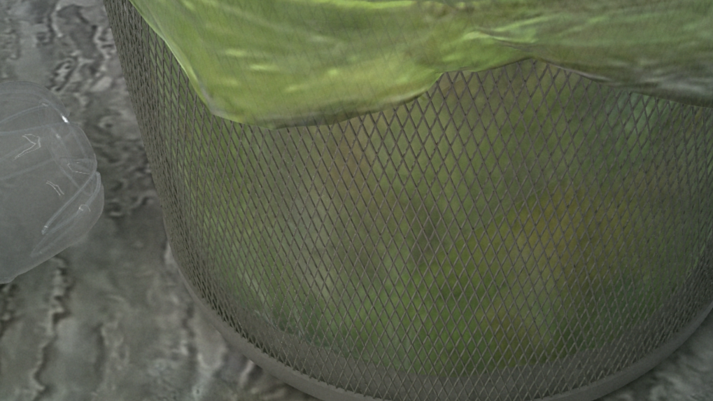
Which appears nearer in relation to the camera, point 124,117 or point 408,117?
point 408,117

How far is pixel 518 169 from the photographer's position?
0.398 metres

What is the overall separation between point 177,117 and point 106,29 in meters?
0.216

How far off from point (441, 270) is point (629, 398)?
11.0cm

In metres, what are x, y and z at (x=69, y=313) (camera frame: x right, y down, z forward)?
(-0.102, 0.040, 0.537)

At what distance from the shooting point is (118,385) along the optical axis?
1.692ft

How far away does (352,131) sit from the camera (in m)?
0.393

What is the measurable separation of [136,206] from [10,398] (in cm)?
9.3

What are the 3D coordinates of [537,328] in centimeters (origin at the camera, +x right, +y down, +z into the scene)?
(5.5, 3.9, 45.9)

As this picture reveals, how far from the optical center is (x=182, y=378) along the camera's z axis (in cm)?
51.7

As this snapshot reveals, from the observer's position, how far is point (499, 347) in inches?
18.29

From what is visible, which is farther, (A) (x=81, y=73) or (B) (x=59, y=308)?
(A) (x=81, y=73)

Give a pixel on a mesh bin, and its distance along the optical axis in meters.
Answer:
[582,385], 0.506 meters

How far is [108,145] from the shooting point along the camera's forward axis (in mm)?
593

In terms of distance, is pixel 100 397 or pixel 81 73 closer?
pixel 100 397

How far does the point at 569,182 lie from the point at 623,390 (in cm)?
12.8

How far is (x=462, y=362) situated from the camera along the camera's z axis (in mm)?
470

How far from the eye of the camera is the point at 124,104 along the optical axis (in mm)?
609
